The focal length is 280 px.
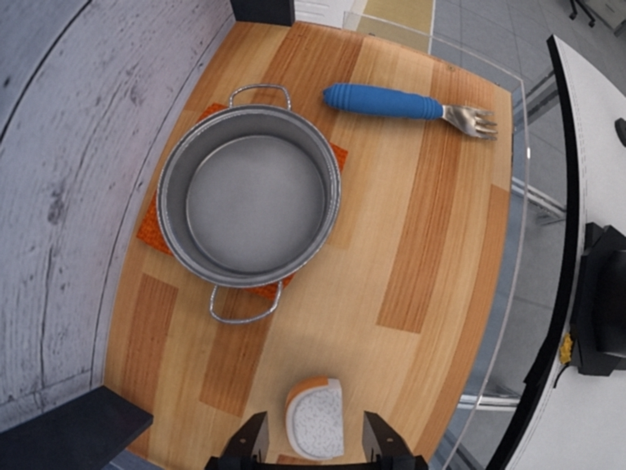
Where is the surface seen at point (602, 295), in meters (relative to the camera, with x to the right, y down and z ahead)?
(0.263, 0.055, 0.152)

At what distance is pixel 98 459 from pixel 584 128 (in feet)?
1.71

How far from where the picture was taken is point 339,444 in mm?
141

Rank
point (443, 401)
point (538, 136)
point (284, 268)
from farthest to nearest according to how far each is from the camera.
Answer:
point (538, 136) → point (443, 401) → point (284, 268)

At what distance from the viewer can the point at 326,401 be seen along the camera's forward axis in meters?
0.14

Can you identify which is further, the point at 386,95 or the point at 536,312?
the point at 536,312

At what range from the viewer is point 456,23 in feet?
2.78

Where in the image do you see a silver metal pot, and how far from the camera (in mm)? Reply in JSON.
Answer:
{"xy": [222, 217], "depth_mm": 170}

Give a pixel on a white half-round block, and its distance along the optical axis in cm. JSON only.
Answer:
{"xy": [314, 396], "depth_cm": 14.6}

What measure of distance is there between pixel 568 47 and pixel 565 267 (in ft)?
1.09

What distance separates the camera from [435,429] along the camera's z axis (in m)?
0.16

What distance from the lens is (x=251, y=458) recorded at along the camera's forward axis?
0.09 metres

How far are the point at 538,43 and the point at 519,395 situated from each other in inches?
61.77

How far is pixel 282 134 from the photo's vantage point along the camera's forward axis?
17.2cm

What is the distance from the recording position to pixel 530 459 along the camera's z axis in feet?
0.51

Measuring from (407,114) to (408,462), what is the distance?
20.2 cm

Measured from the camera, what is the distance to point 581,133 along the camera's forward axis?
0.20 meters

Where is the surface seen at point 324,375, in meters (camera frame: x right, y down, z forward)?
(0.007, 0.089, 0.162)

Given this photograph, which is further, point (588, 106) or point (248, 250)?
point (588, 106)

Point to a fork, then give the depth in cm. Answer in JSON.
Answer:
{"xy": [420, 105], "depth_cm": 17.0}
